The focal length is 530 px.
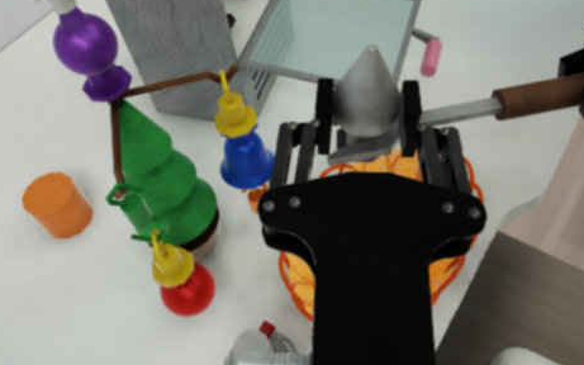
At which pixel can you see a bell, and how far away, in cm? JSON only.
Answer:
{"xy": [241, 171], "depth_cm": 36.7}

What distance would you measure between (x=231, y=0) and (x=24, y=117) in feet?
0.826

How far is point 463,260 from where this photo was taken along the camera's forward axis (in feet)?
1.158

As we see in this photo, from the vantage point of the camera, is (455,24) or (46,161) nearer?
(46,161)

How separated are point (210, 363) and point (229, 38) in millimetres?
246

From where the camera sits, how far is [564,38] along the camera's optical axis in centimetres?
53.2

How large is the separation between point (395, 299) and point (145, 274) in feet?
0.949

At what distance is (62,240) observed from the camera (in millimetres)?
457

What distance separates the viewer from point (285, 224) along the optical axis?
0.204 meters

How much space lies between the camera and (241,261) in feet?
1.397

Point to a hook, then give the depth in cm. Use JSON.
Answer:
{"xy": [137, 207], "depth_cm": 28.5}

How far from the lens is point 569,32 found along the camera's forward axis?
1.761ft

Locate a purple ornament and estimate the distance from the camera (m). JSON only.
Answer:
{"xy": [90, 37], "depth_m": 0.263}

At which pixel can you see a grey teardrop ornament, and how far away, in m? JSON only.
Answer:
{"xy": [360, 85], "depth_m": 0.229}

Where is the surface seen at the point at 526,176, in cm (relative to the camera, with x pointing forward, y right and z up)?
(44.3, 19.8, 0.5)

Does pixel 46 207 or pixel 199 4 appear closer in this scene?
pixel 199 4

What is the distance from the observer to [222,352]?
0.384 meters

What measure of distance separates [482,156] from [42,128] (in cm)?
42.9

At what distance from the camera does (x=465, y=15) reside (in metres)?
0.569

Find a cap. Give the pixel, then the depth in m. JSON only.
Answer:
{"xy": [165, 268], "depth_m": 0.335}

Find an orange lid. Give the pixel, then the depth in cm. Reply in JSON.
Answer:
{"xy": [58, 217], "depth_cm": 43.3}

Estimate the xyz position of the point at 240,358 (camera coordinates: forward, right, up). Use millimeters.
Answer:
(189, -19, -63)
